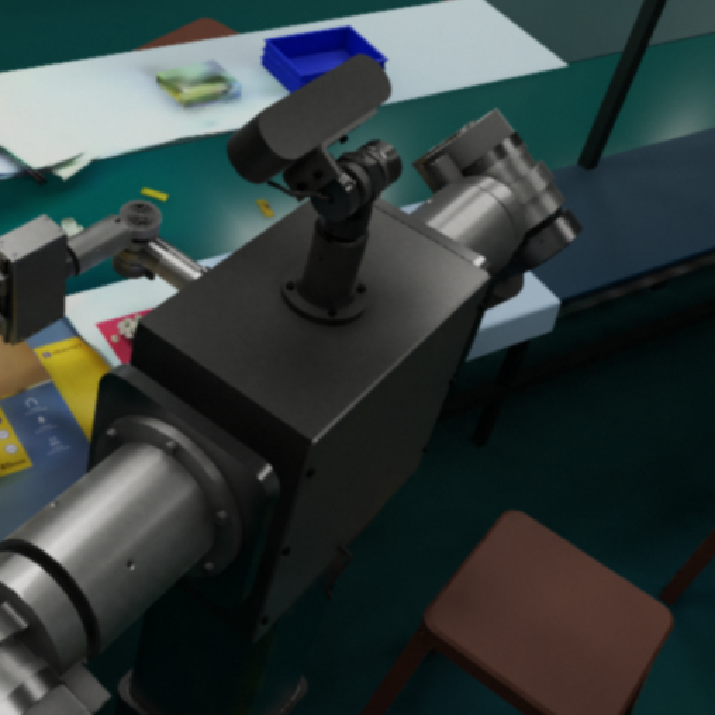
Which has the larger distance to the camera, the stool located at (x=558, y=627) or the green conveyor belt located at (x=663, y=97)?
green conveyor belt
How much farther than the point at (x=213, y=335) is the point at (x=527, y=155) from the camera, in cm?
37
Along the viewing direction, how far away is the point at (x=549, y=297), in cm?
201
